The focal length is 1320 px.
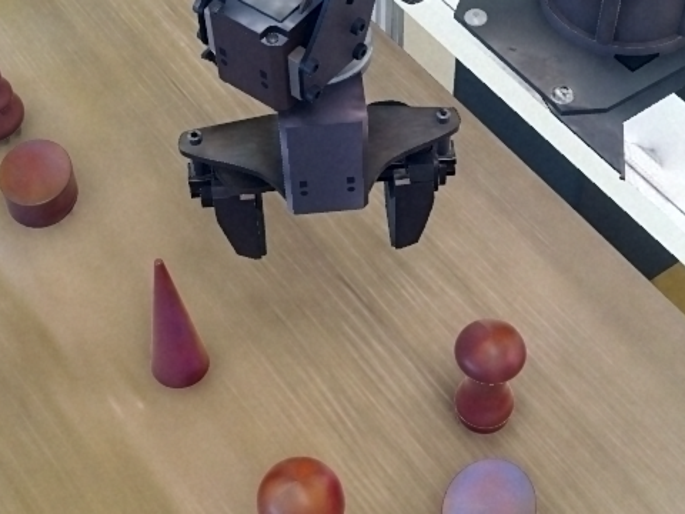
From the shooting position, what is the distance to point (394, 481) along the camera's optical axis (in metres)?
0.539

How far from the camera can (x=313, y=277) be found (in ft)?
1.971

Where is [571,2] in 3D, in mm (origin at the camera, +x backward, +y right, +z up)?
(-678, 118, 131)

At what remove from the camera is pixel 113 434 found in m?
0.554

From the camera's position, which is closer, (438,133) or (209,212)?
(438,133)

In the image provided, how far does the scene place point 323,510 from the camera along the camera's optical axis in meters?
0.458

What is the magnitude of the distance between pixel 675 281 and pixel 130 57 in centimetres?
73.3

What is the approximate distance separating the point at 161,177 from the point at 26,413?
0.137 meters

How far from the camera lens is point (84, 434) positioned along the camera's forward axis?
555mm

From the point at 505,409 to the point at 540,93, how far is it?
0.656 ft

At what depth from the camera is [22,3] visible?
2.334 feet

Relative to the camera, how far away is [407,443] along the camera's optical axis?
1.803ft

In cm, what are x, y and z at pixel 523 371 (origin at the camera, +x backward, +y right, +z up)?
(-56.9, 7.8, -5.0)

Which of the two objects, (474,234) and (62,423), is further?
(474,234)

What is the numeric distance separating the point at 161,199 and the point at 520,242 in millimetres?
171

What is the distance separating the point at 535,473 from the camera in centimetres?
54.0

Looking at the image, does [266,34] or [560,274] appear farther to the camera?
[560,274]
